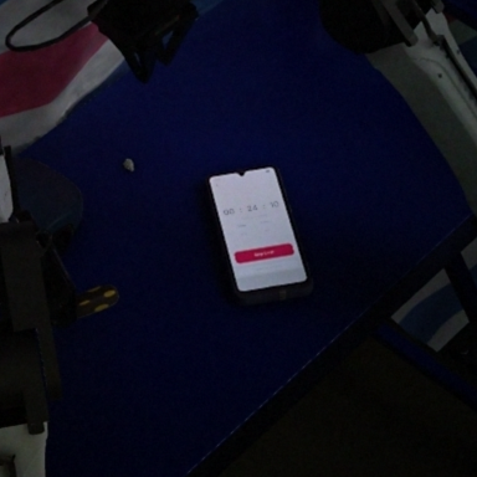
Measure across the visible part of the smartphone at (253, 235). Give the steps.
Real span ~ 7.9 cm
Opposite edges: (219, 244), (295, 225)
Apparent span = sqrt((295 - 219)**2 + (244 - 225)**2) = 78 px
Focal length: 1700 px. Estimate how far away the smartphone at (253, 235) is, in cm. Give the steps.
Distance = focal length * real span / apparent span = 1700 * 7.9 / 78 = 172.2 cm
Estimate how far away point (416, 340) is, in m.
2.52
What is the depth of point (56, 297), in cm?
149.2
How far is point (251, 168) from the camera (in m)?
1.77
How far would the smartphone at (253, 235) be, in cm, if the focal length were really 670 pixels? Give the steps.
Distance = focal length * real span / apparent span = 670 * 7.9 / 78 = 67.9 cm
